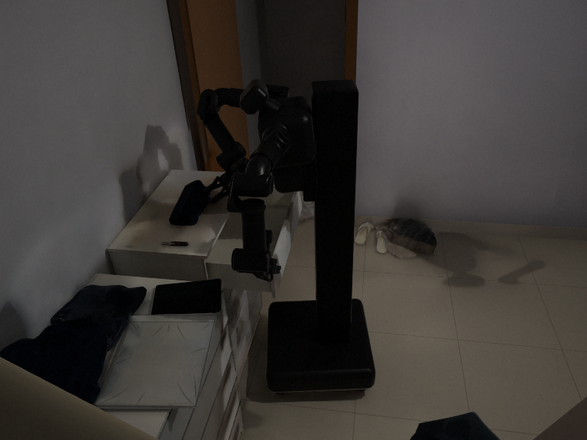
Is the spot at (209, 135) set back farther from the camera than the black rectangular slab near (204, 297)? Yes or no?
Yes.
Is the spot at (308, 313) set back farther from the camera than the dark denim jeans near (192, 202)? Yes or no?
Yes.
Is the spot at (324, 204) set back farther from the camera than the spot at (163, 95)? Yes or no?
No.
